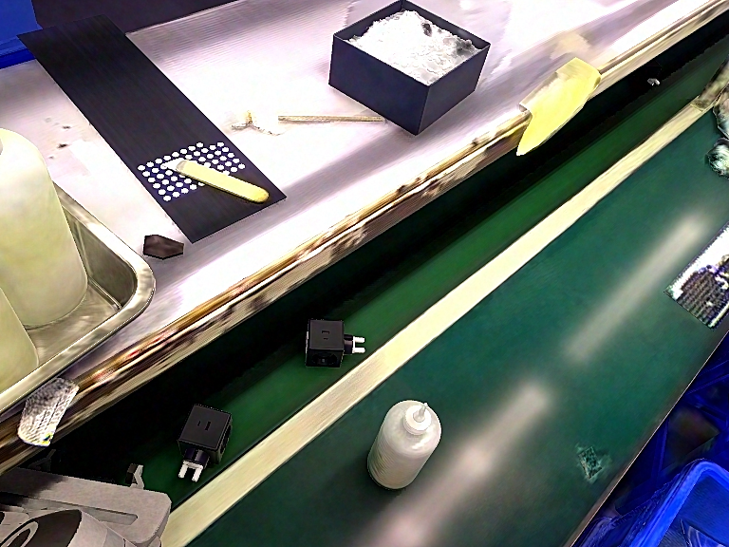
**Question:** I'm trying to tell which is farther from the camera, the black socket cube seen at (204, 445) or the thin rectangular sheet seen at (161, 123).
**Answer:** the black socket cube

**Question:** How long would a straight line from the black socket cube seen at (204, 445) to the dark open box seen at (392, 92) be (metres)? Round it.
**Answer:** roughly 0.52 metres

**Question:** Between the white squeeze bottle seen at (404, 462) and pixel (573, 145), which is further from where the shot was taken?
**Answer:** pixel (573, 145)

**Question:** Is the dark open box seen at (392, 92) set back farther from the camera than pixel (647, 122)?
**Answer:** no

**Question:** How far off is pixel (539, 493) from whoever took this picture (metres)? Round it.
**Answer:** roughly 0.87 metres

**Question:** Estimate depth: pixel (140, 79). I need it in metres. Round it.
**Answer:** roughly 0.68 metres

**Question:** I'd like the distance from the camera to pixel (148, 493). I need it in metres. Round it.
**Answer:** roughly 0.66 metres

